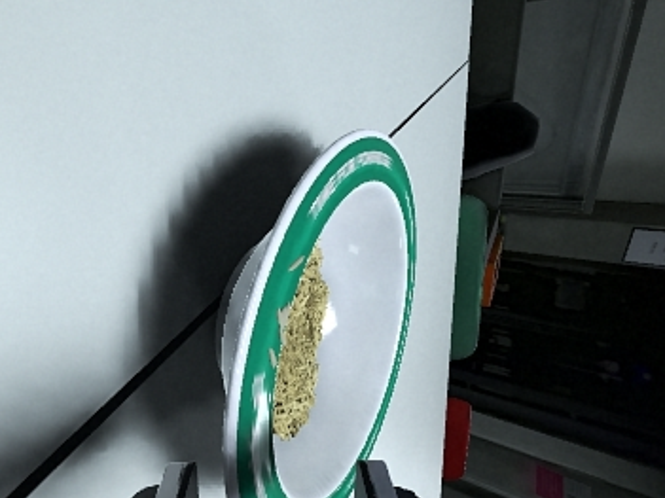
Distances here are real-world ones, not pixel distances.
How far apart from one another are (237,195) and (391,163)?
0.064 metres

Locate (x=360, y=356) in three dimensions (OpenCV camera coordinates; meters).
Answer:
(0.015, 0.060, 0.219)

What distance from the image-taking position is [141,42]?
0.347 feet

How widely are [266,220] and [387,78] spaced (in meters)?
0.167

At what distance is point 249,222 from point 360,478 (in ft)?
0.346

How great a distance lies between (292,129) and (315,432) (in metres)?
0.145

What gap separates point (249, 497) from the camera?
0.100 meters

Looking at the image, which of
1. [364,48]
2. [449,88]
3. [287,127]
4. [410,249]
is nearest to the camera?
[287,127]

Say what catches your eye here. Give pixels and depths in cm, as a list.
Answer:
- dry food [285, 413]: 15.5 cm

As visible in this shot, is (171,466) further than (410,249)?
No

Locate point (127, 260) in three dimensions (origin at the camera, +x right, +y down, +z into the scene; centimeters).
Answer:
(-6.2, 0.3, 11.0)

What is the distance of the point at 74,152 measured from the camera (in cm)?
9.2

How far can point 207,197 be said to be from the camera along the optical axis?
5.41 inches

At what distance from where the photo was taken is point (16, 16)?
7.8 centimetres

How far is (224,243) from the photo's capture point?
149 mm

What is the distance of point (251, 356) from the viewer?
93 millimetres

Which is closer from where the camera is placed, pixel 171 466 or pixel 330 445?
pixel 171 466

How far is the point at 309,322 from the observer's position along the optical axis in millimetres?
202
